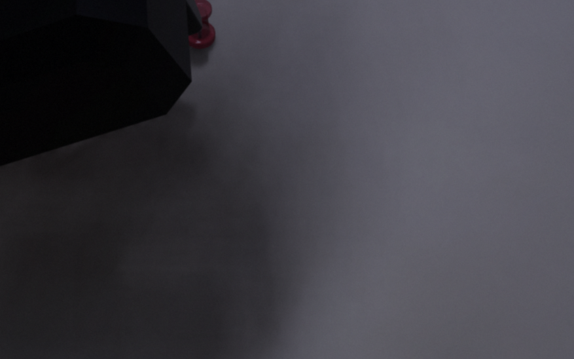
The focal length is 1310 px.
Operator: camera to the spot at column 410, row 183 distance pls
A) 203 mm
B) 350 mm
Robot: B
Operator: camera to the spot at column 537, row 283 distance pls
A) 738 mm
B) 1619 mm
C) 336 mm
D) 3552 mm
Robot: C
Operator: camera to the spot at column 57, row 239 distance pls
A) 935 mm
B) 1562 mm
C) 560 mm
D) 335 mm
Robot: D
